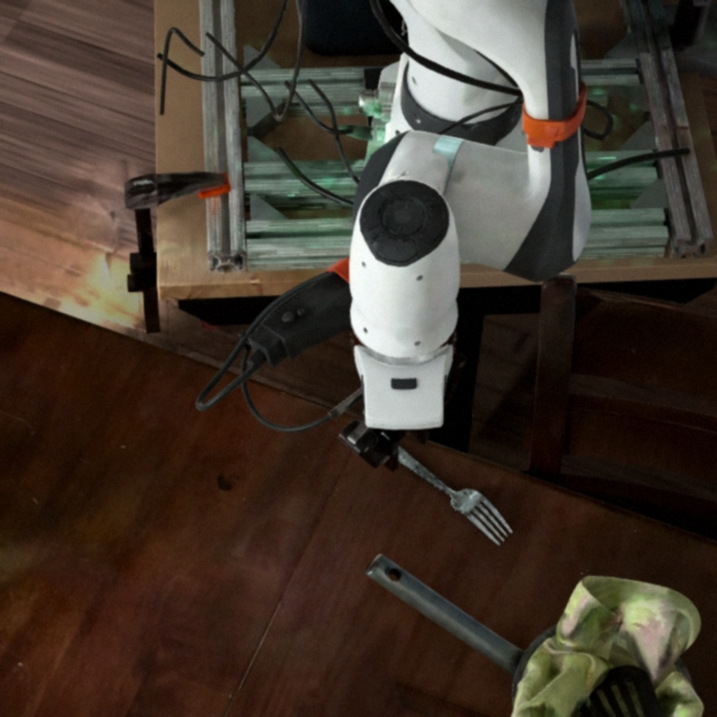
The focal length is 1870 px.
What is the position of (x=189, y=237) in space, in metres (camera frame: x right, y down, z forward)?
(-0.174, -0.124, 1.925)

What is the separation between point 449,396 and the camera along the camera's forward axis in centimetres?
169.2

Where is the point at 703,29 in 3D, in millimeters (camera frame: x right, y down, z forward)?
(376, -358, 2042)

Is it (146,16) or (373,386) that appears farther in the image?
(146,16)

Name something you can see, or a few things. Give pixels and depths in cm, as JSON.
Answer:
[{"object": "silver fork", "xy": [463, 504], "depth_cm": 175.1}, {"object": "metal pot", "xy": [430, 609], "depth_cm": 160.4}]

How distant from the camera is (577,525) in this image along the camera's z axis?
1.759 metres

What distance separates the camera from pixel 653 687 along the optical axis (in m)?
1.611

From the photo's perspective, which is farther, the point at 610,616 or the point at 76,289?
the point at 76,289

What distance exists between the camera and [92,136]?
301.2 cm

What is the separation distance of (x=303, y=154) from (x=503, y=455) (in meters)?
0.830

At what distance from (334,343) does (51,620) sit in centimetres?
115.0

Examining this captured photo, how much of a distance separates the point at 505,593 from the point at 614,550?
0.113m

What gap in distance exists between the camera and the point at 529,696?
5.093 feet

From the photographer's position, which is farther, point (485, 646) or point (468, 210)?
point (485, 646)

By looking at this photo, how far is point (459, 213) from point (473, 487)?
1.246 feet

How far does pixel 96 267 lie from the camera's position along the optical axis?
2.867m

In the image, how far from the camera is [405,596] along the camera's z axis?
1.605 metres

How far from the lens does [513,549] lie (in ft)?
5.721
